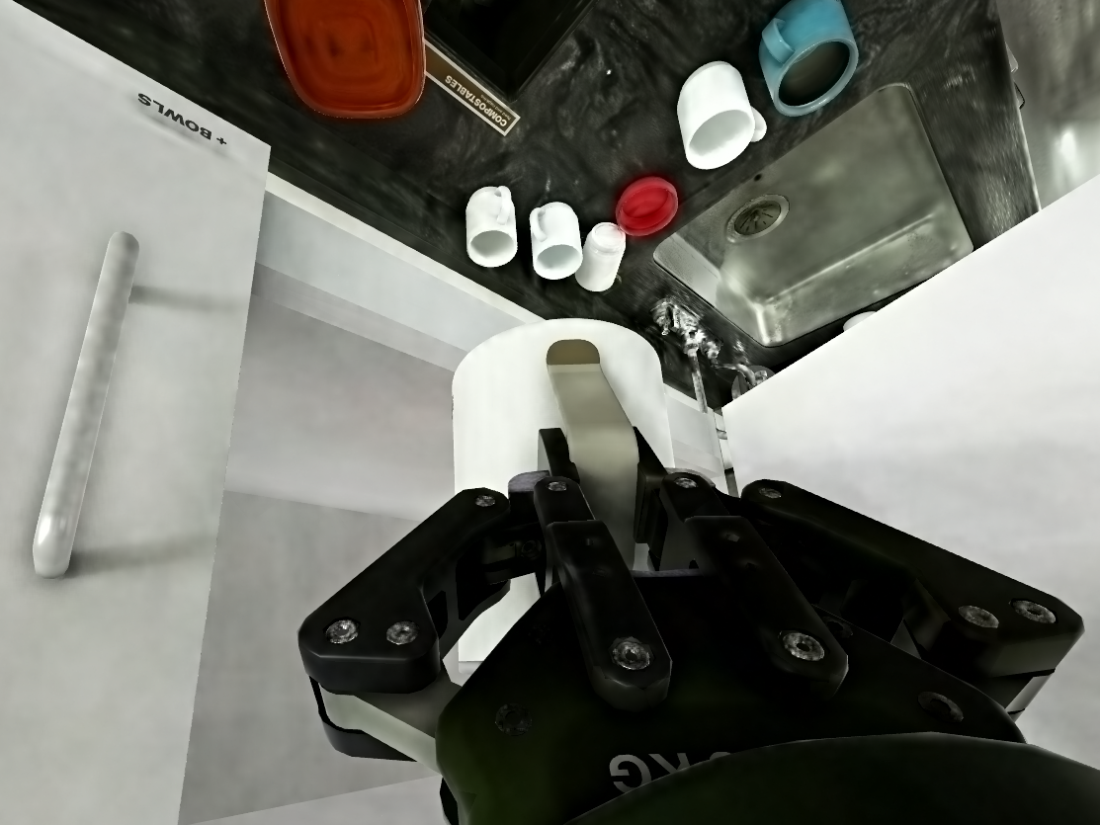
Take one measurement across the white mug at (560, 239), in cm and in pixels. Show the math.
Physical size ≈ 7.6 cm
Edges: (531, 243), (580, 237)
Size in pixels = √((580 − 531)² + (243 − 237)²) = 49 px
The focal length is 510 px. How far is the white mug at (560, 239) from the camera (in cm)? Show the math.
Distance from the camera = focal length × physical size ÷ size in pixels = 510 × 7.6 ÷ 49 = 79.1 cm
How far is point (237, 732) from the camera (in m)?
0.443
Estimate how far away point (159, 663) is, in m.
0.158
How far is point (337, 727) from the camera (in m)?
0.091
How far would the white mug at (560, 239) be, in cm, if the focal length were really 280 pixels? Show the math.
Distance from the camera = focal length × physical size ÷ size in pixels = 280 × 7.6 ÷ 49 = 43.4 cm
